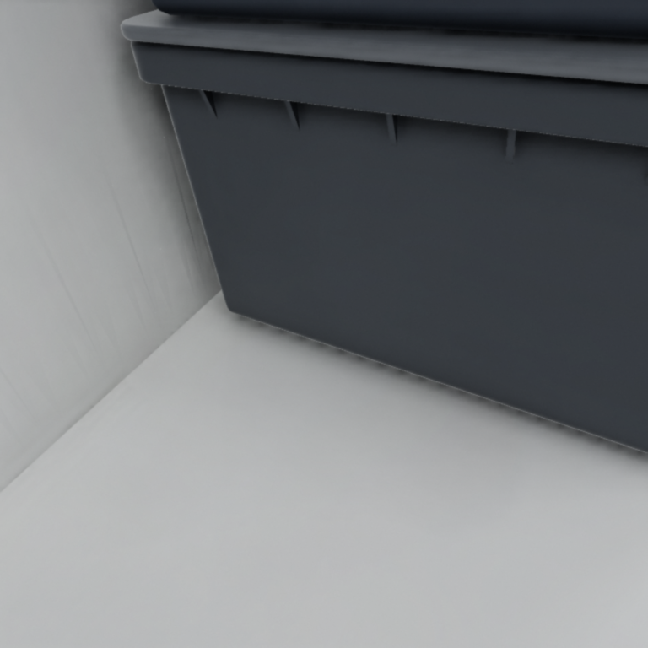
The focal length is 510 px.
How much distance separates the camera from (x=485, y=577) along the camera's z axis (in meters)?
0.158

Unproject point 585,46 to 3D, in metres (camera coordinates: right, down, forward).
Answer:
(0.060, -0.064, 0.117)

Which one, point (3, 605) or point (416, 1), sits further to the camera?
point (3, 605)

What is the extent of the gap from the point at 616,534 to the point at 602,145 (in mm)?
122

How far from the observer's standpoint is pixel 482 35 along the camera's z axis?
0.130 meters

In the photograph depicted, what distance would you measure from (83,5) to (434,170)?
0.427 feet

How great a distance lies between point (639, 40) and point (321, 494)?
16.1cm

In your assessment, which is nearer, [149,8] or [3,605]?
[3,605]

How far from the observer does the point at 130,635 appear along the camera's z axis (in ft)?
0.496

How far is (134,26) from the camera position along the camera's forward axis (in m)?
0.164

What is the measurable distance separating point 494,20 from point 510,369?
11.4 cm

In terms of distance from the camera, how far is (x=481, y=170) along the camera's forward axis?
5.70 inches

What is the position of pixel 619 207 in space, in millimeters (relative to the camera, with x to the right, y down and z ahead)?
(77, -31, 133)

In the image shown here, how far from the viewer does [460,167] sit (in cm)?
14.7

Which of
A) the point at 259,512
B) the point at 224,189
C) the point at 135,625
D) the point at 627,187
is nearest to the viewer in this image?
the point at 627,187

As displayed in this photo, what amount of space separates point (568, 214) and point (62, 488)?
0.641 feet

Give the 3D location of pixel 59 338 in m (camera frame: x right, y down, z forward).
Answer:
(-0.103, 0.006, 0.199)

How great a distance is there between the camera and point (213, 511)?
0.589ft

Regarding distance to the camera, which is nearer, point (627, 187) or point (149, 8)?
point (627, 187)

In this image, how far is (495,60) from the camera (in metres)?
0.119

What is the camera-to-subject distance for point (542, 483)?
0.180m

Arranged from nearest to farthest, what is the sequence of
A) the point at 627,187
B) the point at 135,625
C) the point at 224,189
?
the point at 627,187, the point at 135,625, the point at 224,189
